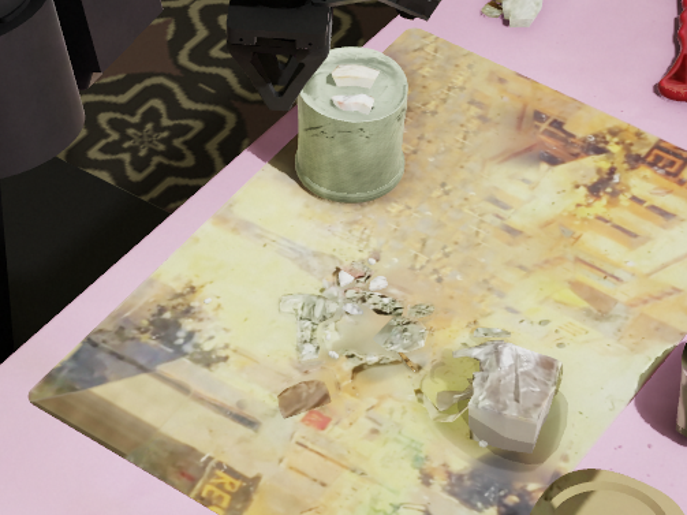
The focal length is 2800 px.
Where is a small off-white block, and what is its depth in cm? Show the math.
Location: (355, 77)
Edges: (332, 73), (376, 77)
Apparent size = √((376 - 332)² + (77 - 73)²) = 44 px
True size ≈ 3.2 cm
Distance from the camera = focal length · true size / apparent size = 2800 · 3.2 / 44 = 203.6 cm
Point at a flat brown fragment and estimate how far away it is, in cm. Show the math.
Location: (299, 394)
Edges: (278, 405), (327, 388)
Apparent size = √((327 - 278)² + (405 - 388)²) = 52 px
True size ≈ 3.7 cm
Distance from the camera = focal length · true size / apparent size = 2800 · 3.7 / 52 = 199.2 cm
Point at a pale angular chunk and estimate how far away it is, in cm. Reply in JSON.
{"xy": [519, 3], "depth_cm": 215.1}
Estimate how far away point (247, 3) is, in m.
1.820
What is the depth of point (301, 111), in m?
1.979
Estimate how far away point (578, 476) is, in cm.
172.5
